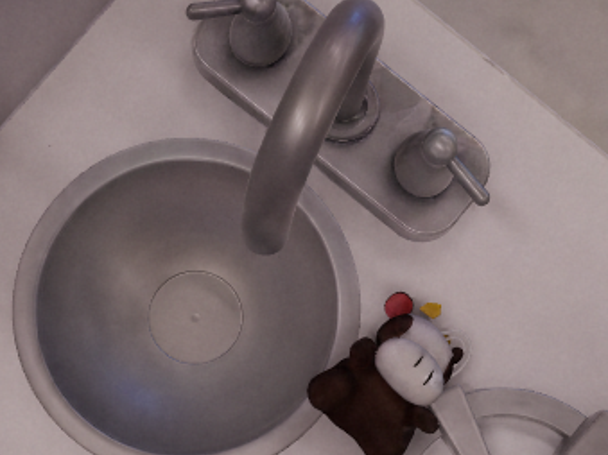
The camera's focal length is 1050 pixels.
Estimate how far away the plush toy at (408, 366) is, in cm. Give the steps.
Physical size ~ 6.5 cm
Endpoints: (346, 433), (443, 331)
Apparent size = sqrt((443 - 346)**2 + (433 - 331)**2) = 141 px
Distance from the camera = focal length * physical size / apparent size = 1050 * 6.5 / 141 = 48.4 cm
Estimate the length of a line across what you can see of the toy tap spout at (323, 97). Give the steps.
Physical size ~ 10.2 cm
Endpoints: (248, 248), (372, 0)
Apparent size = sqrt((372 - 248)**2 + (248 - 0)**2) = 277 px
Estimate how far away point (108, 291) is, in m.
0.552
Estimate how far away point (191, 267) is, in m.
0.567
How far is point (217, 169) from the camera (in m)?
0.520
